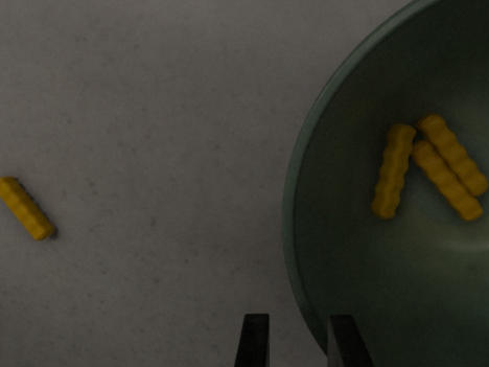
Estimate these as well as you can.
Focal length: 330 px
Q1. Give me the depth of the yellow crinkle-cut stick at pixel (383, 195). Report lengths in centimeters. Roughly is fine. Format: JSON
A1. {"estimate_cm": 17}

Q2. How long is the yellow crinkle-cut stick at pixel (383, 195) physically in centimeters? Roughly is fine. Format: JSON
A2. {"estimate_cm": 5}

